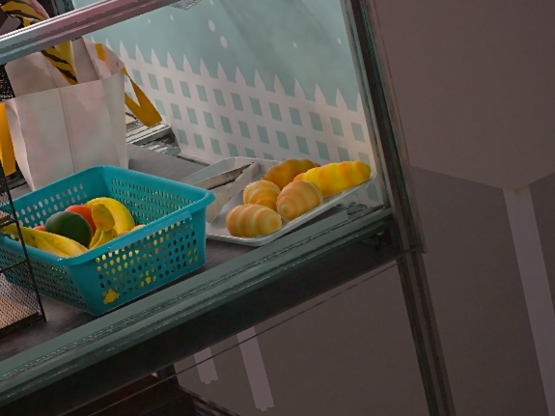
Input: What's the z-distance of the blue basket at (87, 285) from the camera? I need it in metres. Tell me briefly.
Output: 2.66 meters from the camera.
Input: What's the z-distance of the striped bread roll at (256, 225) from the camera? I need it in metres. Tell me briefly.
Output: 2.79 meters from the camera.
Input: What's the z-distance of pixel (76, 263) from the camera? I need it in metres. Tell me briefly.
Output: 2.63 meters from the camera.
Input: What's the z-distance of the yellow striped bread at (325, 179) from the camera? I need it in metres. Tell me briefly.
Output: 2.90 meters from the camera.
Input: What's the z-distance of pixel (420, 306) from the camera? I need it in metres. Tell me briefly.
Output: 2.94 meters from the camera.
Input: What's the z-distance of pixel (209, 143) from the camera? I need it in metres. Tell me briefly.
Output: 3.40 meters from the camera.
